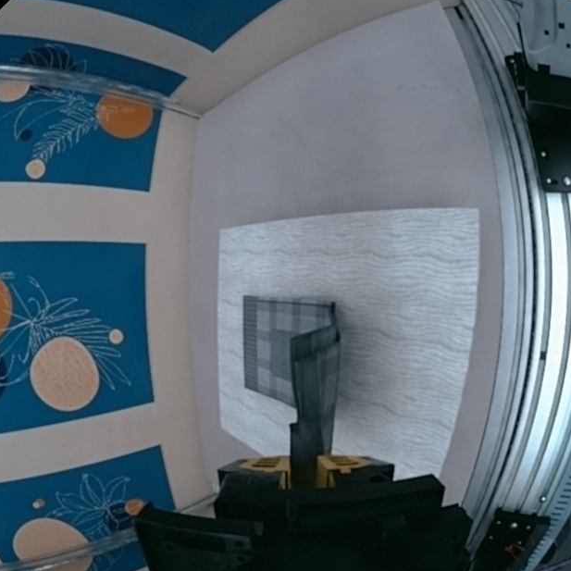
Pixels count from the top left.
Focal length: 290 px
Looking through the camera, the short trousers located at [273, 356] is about 37.1 centimeters away.
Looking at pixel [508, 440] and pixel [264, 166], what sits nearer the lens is pixel [508, 440].
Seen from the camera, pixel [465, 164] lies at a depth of 29.3 centimeters.
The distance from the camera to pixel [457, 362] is 22.3 centimeters.
